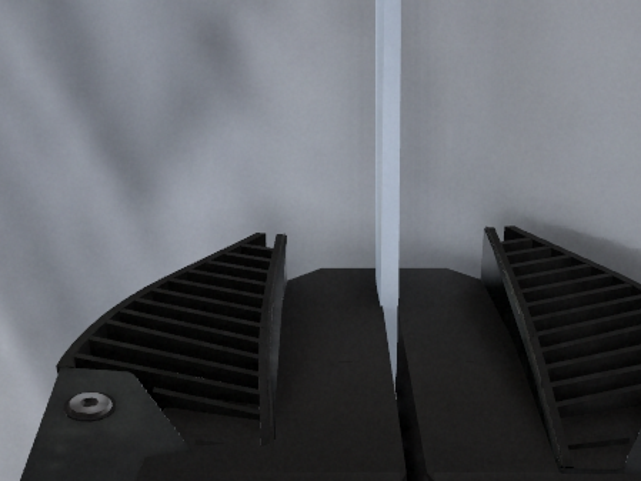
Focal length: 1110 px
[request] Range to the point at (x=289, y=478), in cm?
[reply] It's about 10.8 cm away.
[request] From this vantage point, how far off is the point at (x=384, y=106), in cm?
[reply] Close to 15.5 cm.
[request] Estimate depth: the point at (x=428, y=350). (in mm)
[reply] Depth: 140 mm.
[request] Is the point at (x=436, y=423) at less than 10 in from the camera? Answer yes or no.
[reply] Yes
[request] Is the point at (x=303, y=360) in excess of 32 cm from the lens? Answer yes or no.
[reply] No
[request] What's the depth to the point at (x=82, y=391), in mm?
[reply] I'd say 123 mm.
